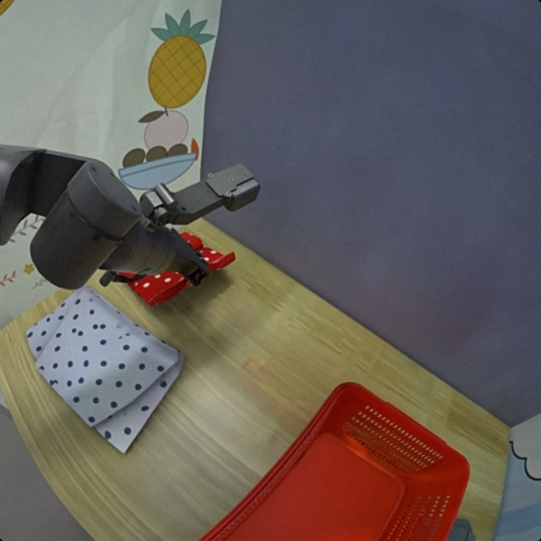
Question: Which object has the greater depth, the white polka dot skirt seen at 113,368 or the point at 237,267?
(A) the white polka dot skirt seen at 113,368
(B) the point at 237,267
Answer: B

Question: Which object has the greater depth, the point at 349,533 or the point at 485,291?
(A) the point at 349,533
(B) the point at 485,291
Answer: B

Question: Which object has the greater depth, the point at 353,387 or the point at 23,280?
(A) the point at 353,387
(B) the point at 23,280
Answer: B

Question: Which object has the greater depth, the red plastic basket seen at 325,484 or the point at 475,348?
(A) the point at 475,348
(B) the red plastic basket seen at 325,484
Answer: A

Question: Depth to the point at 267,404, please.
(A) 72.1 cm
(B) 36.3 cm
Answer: B

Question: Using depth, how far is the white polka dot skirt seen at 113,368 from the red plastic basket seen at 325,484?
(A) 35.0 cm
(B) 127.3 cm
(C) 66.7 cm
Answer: A

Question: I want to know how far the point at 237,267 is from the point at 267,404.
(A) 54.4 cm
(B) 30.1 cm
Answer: B

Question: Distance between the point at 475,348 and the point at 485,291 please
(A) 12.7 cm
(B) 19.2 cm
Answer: A

